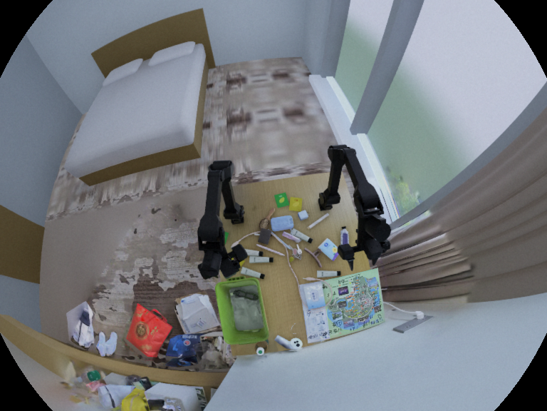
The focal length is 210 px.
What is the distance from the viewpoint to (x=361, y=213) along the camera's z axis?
0.577 meters

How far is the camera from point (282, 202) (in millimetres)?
1086

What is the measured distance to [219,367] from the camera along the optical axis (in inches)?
44.27

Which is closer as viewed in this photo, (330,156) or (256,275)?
(330,156)

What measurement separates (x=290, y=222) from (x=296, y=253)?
154 millimetres

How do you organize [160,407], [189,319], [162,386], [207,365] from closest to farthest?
[160,407] < [162,386] < [207,365] < [189,319]

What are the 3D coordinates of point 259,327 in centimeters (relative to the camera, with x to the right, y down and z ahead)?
(-6.3, 55.7, 83.4)

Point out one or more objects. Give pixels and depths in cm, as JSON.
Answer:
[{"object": "red bag", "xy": [152, 331], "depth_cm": 135.7}, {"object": "blue tissue pack", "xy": [325, 247], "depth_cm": 96.2}, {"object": "blue bag", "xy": [181, 345], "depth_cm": 124.9}, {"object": "green bin", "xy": [234, 338], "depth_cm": 73.2}, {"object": "flat grey packet", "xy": [254, 320], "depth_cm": 84.7}, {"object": "green map sheet", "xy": [349, 312], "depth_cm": 86.7}]

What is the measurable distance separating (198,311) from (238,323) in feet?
2.811

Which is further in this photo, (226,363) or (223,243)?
(226,363)

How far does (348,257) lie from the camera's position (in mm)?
621

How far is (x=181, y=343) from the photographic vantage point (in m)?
1.272

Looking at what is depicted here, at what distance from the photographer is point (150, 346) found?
1.279 metres

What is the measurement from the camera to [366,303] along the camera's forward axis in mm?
878

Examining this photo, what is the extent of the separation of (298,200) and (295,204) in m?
0.026

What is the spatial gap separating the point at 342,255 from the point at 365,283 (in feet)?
1.454

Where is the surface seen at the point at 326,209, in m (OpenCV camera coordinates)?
(0.271, 0.020, 1.038)

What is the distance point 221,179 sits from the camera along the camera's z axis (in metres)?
0.652
